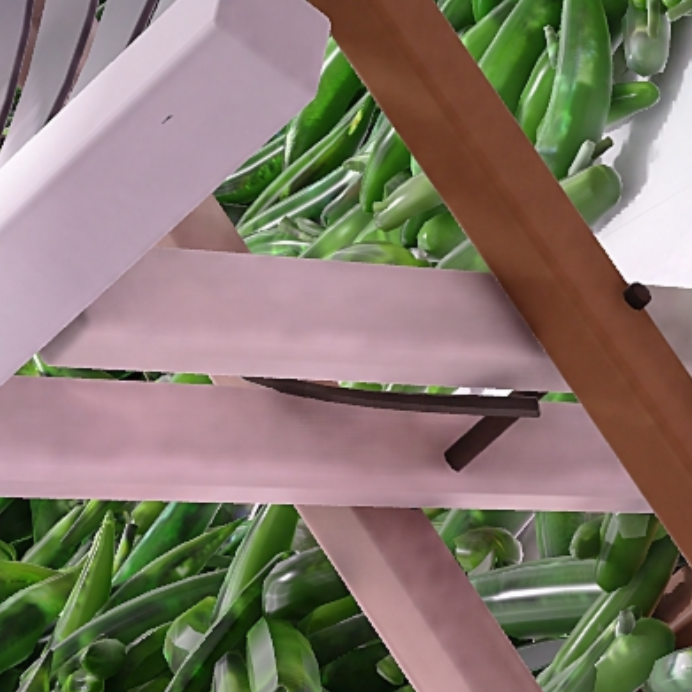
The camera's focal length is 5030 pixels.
distance from camera to the loose chili at x=469, y=545 (m) = 1.9
the wooden furniture at x=98, y=202 camera depth (m) = 1.3
which nearer the surface at x=533, y=15 or the surface at x=128, y=416 = surface at x=128, y=416
which nearer the surface at x=392, y=457 or the surface at x=406, y=227 = surface at x=392, y=457
more distant of the surface at x=154, y=659 / the surface at x=673, y=438 = surface at x=154, y=659
the surface at x=586, y=567 distance from viewpoint (m) = 1.8
Euclidean the surface at x=128, y=416–the loose chili at x=469, y=545 (m) = 0.5
